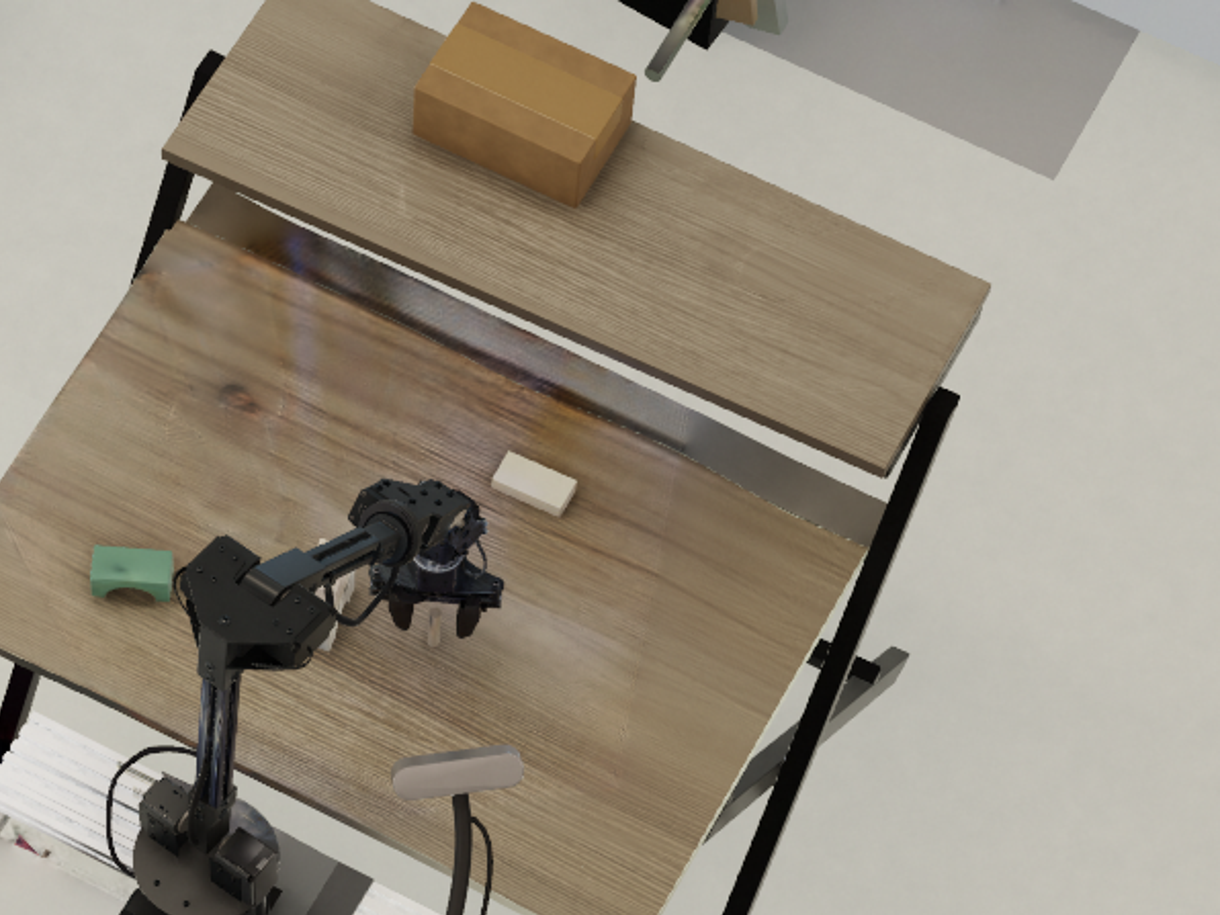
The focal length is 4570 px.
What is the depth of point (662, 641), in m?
3.56
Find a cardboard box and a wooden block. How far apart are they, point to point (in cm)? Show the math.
Cardboard box: at (508, 103), depth ~ 357.1 cm
Wooden block: at (541, 482), depth ~ 361.2 cm
Offset across the image ~ 29.6 cm
Depth offset = 361.2 - 357.1 = 4.1 cm
Total distance = sqrt(offset across the image**2 + depth offset**2) = sqrt(29.6**2 + 4.1**2) = 29.9 cm
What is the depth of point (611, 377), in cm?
368.3
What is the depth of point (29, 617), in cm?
355.6
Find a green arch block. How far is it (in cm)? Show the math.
Pixel: (154, 565)
Edges: (92, 570), (171, 576)
Apparent size = sqrt((171 - 92)**2 + (576 - 570)**2) = 79 px
Real size ~ 6.2 cm
Distance from the camera = focal length * real size / apparent size = 4570 * 6.2 / 79 = 358.7 cm
